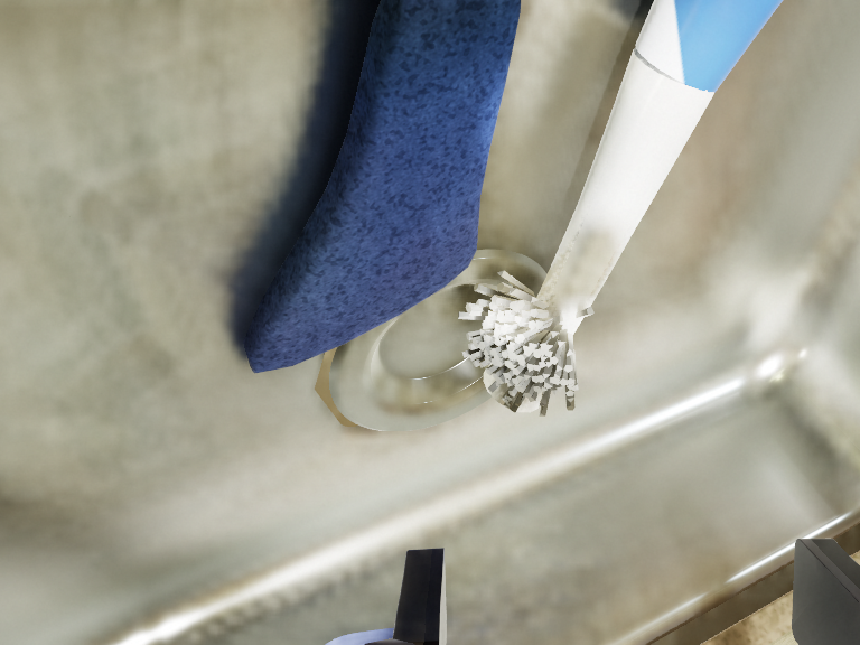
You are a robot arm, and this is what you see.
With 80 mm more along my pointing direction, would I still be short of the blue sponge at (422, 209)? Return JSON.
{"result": true}
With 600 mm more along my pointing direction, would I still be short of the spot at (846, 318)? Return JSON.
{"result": false}
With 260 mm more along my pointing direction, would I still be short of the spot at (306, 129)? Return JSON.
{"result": false}
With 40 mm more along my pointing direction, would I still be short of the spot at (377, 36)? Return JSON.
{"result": true}
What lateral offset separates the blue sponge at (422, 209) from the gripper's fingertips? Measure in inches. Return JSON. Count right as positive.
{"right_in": -1.8}
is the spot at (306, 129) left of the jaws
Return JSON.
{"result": true}
